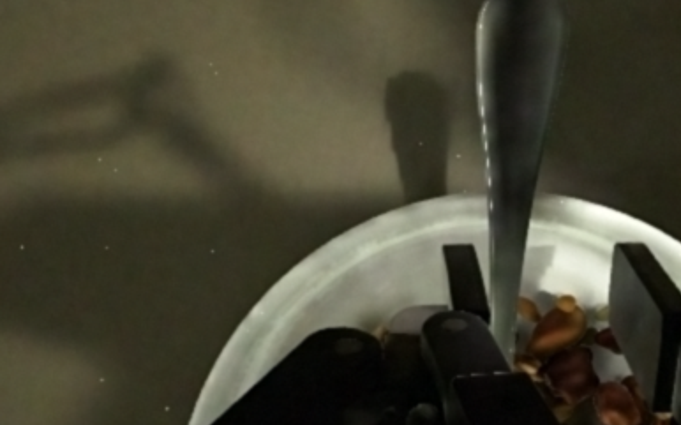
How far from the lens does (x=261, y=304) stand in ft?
0.58

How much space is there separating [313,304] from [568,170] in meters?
0.10

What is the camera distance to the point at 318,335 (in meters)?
0.12

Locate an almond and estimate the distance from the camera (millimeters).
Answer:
(554, 325), 218 millimeters

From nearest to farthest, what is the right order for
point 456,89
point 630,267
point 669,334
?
point 669,334, point 630,267, point 456,89

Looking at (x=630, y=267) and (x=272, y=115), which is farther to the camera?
(x=272, y=115)

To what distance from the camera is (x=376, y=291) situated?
218mm

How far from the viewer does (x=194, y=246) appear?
0.25m

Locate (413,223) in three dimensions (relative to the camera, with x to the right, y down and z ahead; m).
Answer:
(0.018, 0.003, 0.177)

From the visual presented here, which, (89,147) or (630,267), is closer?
(630,267)

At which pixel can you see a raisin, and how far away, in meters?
[563, 365], 0.217 meters

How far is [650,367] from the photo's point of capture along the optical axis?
0.14 meters

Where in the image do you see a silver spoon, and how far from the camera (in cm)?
(507,57), 15.7 cm

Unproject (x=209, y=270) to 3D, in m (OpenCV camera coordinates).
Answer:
(-0.044, 0.020, 0.252)

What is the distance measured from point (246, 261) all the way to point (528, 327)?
9.8 centimetres

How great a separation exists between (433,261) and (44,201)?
0.14 metres

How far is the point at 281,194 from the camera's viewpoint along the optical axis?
25.0cm

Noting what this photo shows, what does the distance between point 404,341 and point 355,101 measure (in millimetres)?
132

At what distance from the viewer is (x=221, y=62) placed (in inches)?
9.90

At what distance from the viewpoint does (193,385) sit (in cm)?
25.3
